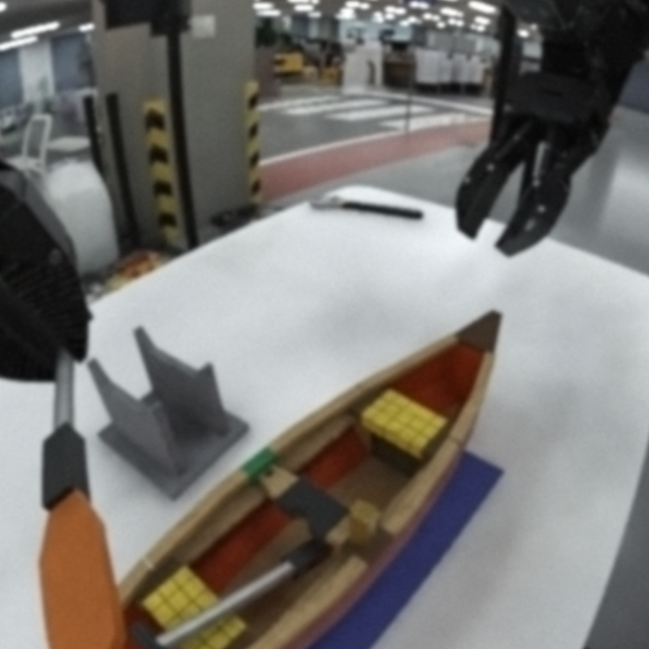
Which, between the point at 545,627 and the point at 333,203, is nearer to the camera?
the point at 545,627

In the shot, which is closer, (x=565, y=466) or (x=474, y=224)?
(x=565, y=466)

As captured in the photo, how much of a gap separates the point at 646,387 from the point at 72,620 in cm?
47.3

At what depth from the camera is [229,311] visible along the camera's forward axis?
0.503 m

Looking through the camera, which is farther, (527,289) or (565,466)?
(527,289)

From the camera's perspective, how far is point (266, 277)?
564 millimetres

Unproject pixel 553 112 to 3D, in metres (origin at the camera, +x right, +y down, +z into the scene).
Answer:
(0.179, -0.182, 0.330)

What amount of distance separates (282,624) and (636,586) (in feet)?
3.712

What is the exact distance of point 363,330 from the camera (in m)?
0.464

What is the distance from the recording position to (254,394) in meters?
0.393

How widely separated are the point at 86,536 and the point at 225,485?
0.153m

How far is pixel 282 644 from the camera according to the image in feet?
0.559

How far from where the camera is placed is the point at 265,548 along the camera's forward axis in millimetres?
265

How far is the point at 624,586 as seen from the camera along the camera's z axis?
33.18 inches

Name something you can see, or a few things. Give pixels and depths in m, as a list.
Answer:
- paddle [81,627]: 0.078 m
- cradle [186,404]: 0.351 m
- canoe [457,385]: 0.360 m
- shaft [145,634]: 0.154 m
- seat [400,428]: 0.280 m
- yoke [292,491]: 0.244 m

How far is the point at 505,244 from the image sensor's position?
35.4cm

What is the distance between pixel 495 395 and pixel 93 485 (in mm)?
336

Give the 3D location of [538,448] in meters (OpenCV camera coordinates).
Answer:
(0.163, 0.095, 0.325)
